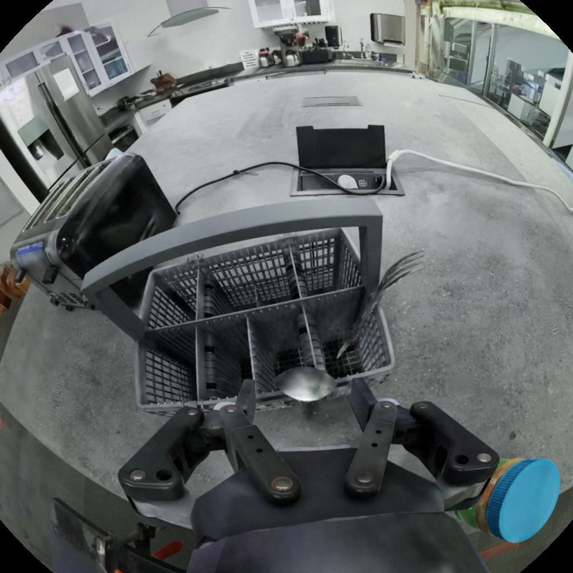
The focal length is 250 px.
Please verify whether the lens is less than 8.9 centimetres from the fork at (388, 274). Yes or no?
no
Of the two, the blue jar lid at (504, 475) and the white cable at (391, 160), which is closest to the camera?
blue jar lid
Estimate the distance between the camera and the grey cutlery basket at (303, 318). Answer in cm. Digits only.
23.0
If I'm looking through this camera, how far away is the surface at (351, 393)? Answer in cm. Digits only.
15.6
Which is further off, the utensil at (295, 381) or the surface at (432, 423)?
utensil at (295, 381)
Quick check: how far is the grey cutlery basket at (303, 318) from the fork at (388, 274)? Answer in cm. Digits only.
9.0
